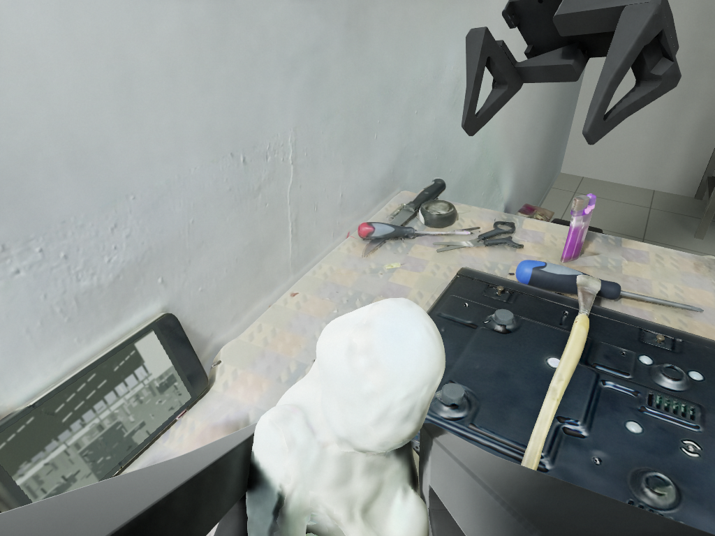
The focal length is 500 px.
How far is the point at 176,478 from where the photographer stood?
6.5 centimetres

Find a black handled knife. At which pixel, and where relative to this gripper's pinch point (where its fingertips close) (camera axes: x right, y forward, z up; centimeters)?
(438,182), offset (11.2, 56.7, 15.6)

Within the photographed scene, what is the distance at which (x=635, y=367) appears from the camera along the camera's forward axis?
35.7cm

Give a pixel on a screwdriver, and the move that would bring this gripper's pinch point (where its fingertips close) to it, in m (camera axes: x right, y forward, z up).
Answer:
[378, 227], offset (0.026, 0.450, 0.086)

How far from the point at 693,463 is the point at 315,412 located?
0.981ft

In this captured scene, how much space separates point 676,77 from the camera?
0.333 meters

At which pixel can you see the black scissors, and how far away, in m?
(474,242), 0.567 m

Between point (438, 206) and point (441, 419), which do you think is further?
point (438, 206)

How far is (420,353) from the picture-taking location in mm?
80

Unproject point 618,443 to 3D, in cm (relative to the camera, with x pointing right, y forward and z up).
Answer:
(15.8, 30.4, -10.6)

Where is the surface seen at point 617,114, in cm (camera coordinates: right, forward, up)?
(16.9, 32.8, 10.0)

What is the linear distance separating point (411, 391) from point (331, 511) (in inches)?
1.12

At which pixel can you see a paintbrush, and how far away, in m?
(558, 384), 0.336 m

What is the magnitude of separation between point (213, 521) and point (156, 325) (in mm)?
302

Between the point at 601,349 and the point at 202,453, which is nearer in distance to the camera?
the point at 202,453

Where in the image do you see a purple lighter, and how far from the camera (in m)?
(580, 211), 0.503 m

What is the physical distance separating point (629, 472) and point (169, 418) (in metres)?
0.295

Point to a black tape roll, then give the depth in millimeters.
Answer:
(437,217), 593 millimeters

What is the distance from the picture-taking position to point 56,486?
11.52 inches

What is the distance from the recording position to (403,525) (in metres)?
0.094

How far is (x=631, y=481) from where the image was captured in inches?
11.11

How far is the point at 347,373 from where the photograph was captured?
0.260 feet
